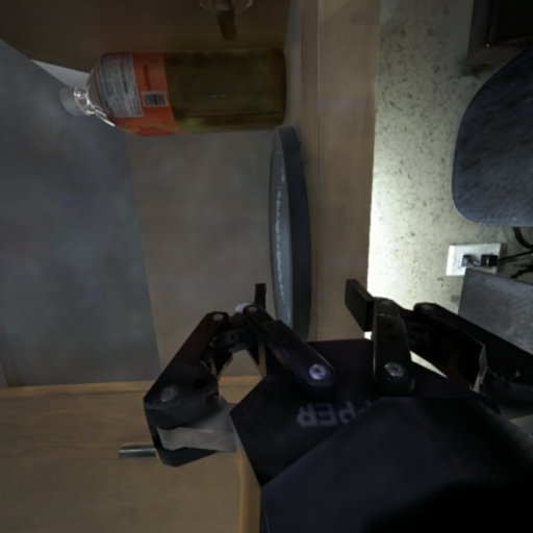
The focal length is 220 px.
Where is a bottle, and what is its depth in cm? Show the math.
Pixel: (239, 96)
Edge pixels: (77, 95), (287, 89)
Size in pixels = √((287 - 77)² + (95 - 89)²) = 210 px
Physical size ≈ 27.7 cm
Depth = focal length × physical size / size in pixels = 220 × 27.7 / 210 = 29.0 cm
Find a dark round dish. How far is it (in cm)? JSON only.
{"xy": [297, 297], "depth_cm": 18.2}
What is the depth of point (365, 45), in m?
0.188
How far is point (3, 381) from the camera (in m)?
0.440
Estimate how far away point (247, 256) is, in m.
0.538
